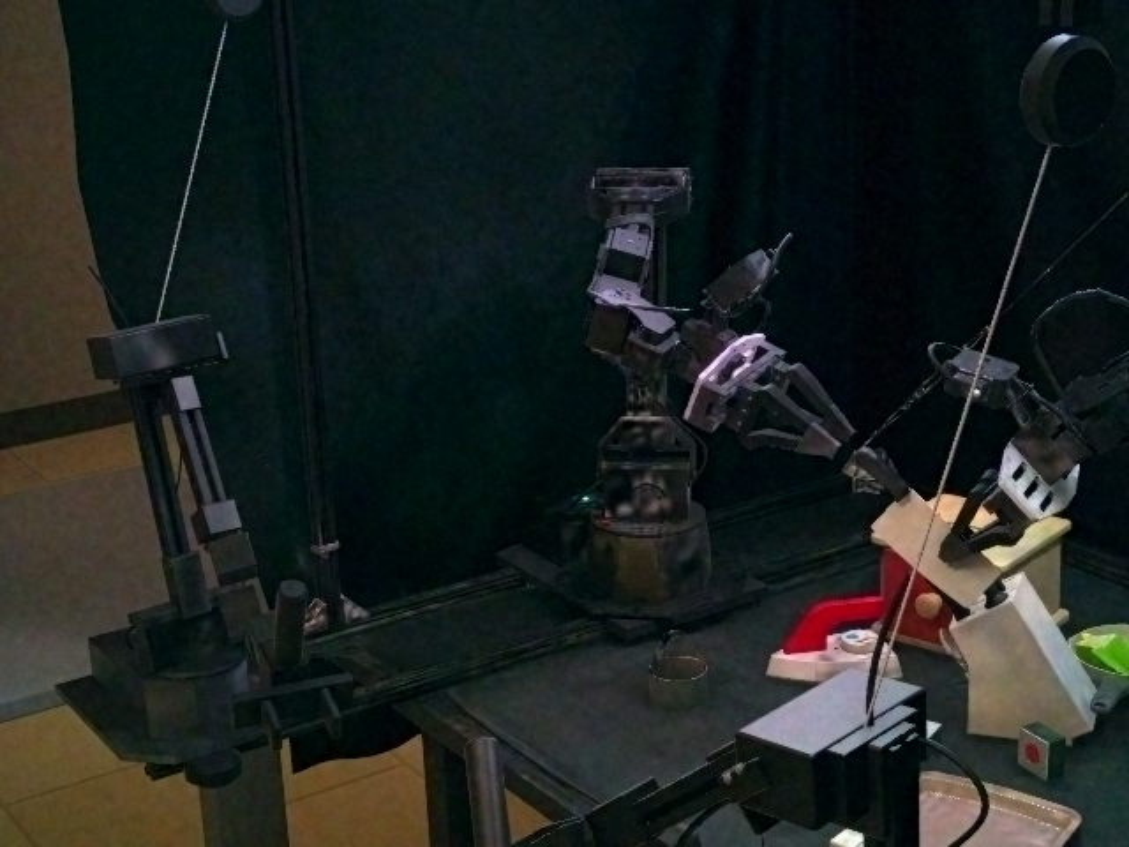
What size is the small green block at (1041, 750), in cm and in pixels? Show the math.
Physical size ≈ 4.7 cm
Edge pixels: (1041, 723), (1041, 778)
Apparent size = 778 - 723 = 55 px
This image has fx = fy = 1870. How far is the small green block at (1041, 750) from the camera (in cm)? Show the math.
Depth = focal length · physical size / apparent size = 1870 · 4.7 / 55 = 159.8 cm
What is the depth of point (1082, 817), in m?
1.552
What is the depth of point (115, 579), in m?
2.238
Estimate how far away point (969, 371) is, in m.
1.458
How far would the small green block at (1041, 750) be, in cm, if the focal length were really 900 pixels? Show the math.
Depth = focal length · physical size / apparent size = 900 · 4.7 / 55 = 76.9 cm
